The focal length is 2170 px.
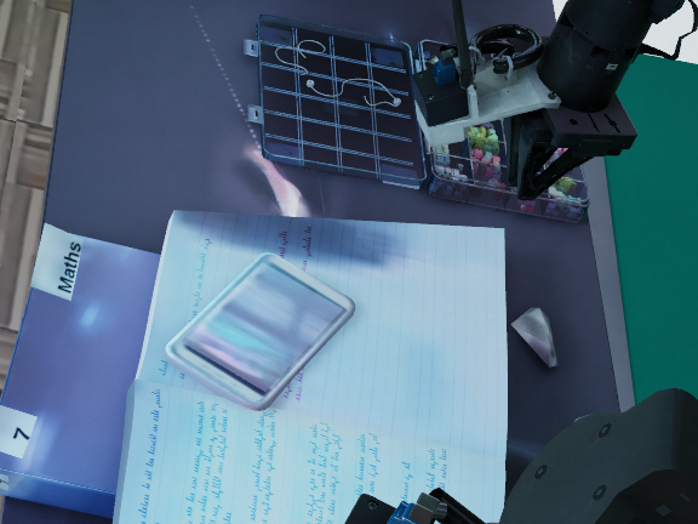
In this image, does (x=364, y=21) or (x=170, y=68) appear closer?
(x=170, y=68)

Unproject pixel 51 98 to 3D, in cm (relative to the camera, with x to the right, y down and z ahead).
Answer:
(-31.3, -17.2, 228.6)

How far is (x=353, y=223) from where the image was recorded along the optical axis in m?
1.498

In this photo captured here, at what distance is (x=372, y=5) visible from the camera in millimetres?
1772

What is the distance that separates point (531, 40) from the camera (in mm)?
1453

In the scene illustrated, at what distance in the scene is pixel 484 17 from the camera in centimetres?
180.5

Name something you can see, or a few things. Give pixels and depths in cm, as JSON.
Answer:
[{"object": "blue school book", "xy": [41, 427], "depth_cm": 129.0}, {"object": "silver-grey angular scrap", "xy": [526, 324], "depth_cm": 150.6}, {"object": "white phone", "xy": [236, 328], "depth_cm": 136.8}]

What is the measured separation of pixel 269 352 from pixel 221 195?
208 mm

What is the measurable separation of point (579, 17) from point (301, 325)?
0.272m

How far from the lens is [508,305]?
153.1 cm

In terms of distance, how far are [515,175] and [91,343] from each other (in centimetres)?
35.0

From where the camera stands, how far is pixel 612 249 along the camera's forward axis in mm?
2332

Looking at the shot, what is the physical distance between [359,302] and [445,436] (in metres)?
0.122

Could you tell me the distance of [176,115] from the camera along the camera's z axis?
5.216 feet

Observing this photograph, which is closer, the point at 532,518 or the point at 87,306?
the point at 532,518

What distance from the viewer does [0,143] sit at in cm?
220.8

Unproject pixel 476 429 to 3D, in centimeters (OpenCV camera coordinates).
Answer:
(8.1, 10.6, 136.8)

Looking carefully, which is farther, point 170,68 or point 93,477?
point 170,68
